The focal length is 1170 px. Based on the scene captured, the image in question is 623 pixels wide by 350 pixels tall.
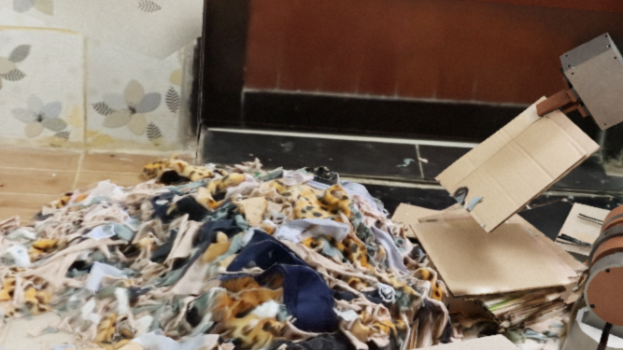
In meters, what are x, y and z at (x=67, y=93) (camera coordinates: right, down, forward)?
(-0.466, -0.155, 2.251)

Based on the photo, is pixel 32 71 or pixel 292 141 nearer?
pixel 32 71

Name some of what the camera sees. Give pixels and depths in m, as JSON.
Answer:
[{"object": "pale blue scrap", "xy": [102, 277], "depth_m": 1.793}, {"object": "cardboard sheet", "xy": [539, 151], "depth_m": 1.856}, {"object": "navy cloth scrap", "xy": [305, 282], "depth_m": 1.665}, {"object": "cream scrap", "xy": [185, 234], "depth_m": 1.790}]

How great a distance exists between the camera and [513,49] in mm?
2383

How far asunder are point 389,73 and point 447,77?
122 millimetres

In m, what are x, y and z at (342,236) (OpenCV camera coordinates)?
(0.046, 0.092, 1.746)

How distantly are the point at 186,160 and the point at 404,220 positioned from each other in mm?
464

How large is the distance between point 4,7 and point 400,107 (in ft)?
2.667

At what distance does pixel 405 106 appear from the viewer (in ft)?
7.983

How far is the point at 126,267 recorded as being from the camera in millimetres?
1825

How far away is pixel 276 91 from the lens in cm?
241.2

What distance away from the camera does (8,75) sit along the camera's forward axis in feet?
7.322

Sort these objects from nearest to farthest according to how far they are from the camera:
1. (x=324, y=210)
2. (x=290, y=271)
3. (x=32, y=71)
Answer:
(x=290, y=271) < (x=324, y=210) < (x=32, y=71)

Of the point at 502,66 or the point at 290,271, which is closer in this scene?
the point at 290,271

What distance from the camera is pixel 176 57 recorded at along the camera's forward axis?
2224 mm

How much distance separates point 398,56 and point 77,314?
3.071ft

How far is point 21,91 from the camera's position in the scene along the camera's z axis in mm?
2246

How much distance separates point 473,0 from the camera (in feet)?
7.661
